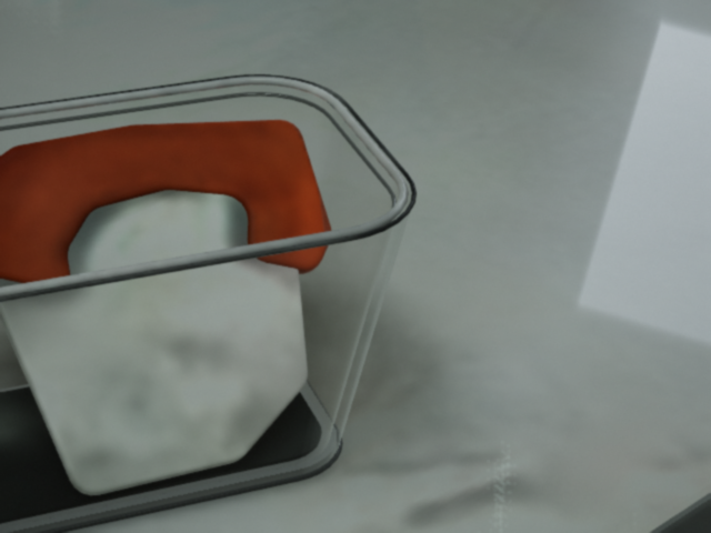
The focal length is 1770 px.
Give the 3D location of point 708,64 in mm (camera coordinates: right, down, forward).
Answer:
(110, -63, 551)

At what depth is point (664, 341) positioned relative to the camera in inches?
16.43

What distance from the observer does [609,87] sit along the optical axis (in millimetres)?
535

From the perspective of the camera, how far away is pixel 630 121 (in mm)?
516

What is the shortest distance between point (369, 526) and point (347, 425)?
3.4 cm

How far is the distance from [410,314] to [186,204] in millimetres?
75

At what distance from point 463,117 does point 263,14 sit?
9.3 cm

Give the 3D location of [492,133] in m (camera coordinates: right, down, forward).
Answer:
(0.039, -0.038, 0.506)

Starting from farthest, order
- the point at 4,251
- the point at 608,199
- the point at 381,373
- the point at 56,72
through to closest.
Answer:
the point at 56,72, the point at 608,199, the point at 381,373, the point at 4,251

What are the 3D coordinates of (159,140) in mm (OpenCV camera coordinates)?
(-41, -27, 374)

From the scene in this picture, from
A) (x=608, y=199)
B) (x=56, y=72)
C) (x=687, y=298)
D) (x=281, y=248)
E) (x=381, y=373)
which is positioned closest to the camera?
(x=281, y=248)

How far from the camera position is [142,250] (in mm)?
368

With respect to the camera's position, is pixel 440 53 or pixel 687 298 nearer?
pixel 687 298

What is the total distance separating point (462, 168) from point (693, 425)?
0.125 m

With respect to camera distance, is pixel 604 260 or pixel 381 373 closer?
pixel 381 373

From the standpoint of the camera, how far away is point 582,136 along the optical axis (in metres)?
0.507

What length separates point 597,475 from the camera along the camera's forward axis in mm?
373

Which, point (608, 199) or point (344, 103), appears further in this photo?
point (608, 199)

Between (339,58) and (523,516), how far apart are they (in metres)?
0.222

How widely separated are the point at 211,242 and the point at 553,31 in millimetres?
229

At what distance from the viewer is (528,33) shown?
567mm

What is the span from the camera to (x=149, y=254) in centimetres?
36.8

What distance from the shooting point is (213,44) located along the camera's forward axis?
1.813 ft
